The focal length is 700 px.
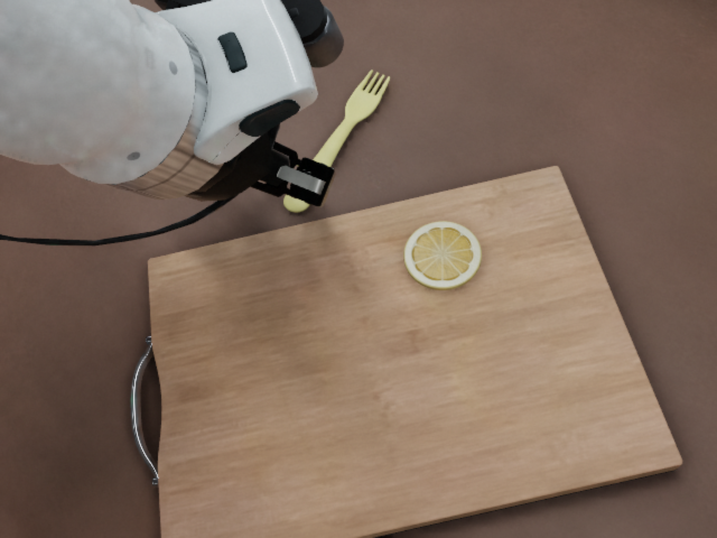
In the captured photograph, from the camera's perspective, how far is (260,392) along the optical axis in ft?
1.608

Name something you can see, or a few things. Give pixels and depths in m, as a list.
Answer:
- wooden cutting board (334, 332): 0.505 m
- pale yellow fork (355, 107): 0.619 m

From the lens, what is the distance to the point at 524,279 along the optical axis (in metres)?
0.507

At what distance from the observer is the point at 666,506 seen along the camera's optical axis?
1.440 ft

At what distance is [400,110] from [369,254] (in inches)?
6.18

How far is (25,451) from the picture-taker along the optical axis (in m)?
0.507

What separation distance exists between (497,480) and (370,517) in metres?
0.084

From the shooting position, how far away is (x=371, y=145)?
1.977ft

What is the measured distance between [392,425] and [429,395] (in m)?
0.032

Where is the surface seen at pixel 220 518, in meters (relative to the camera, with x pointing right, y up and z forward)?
(-0.089, -0.161, 0.452)

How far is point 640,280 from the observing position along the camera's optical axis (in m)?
0.513

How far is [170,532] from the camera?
0.452 meters

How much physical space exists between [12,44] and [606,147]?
1.527ft

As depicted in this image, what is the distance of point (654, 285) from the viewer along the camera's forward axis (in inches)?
20.09

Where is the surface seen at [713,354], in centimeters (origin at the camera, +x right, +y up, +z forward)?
(24.3, -5.9, 48.1)

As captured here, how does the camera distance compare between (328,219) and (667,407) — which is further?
(328,219)

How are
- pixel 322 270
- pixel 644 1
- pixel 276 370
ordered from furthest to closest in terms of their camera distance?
1. pixel 644 1
2. pixel 322 270
3. pixel 276 370

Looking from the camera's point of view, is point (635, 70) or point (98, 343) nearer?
point (98, 343)
